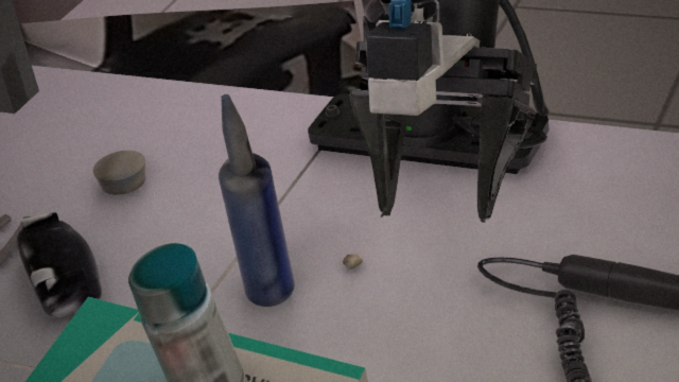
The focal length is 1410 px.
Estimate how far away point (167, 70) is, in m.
2.123
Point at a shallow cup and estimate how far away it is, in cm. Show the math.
Location: (126, 165)
Edge pixels: (94, 174), (145, 170)
Apparent size = sqrt((145 - 94)^2 + (174 - 170)^2) = 51 px
Actual size: about 4.4 cm
Depth = focal length * actual size / apparent size = 1410 * 4.4 / 51 = 121.6 cm
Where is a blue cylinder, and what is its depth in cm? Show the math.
Location: (260, 198)
Edge pixels: (225, 205), (275, 194)
Apparent size = sqrt((275 - 225)^2 + (205 - 194)^2) = 51 px
Actual size: about 3.7 cm
Depth = focal length * actual size / apparent size = 1410 * 3.7 / 51 = 102.3 cm
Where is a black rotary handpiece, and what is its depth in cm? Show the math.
Location: (640, 281)
Edge pixels: (608, 297), (615, 262)
Apparent size = sqrt((615 - 608)^2 + (297 - 262)^2) = 36 px
Actual size: about 2.6 cm
Depth = focal length * actual size / apparent size = 1410 * 2.6 / 36 = 101.8 cm
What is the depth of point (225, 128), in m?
0.982
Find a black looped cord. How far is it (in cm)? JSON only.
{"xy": [500, 280], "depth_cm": 101.4}
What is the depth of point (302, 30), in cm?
211.5
